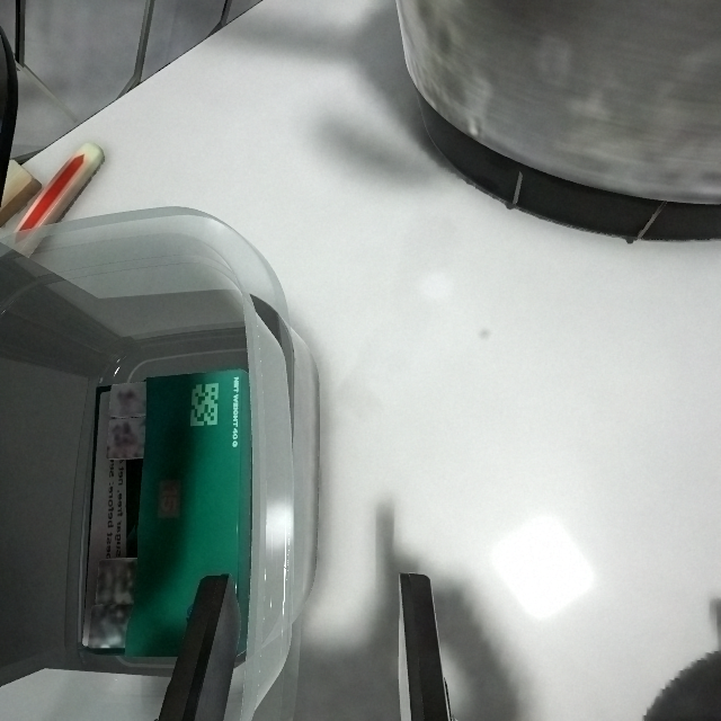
**Question:** Is the point at (255, 9) nearer the camera than the point at (597, 255) is? (Y/N)
**Answer:** N

**Question:** The red-striped white utensil at (49, 211) is how far from the camera? Report lengths in m. Digits only.
**Answer:** 0.283

**Question:** Could you check if the point at (409, 386) is closer to the camera than 0.1m? (Y/N)
**Answer:** N

**Question:** Estimate depth: the point at (564, 508). Report lengths in m. Digits only.
**Answer:** 0.205

**Question:** What's the camera depth reading for the point at (199, 139)? Report lengths in m. Digits only.
**Answer:** 0.288

**Question:** Are the camera and the point at (542, 545) separated by more than 0.46m? (Y/N)
**Answer:** N

**Question:** Work out how far the point at (719, 471) is from the camera's viewpoint. Report lengths in m. Digits only.
**Answer:** 0.198

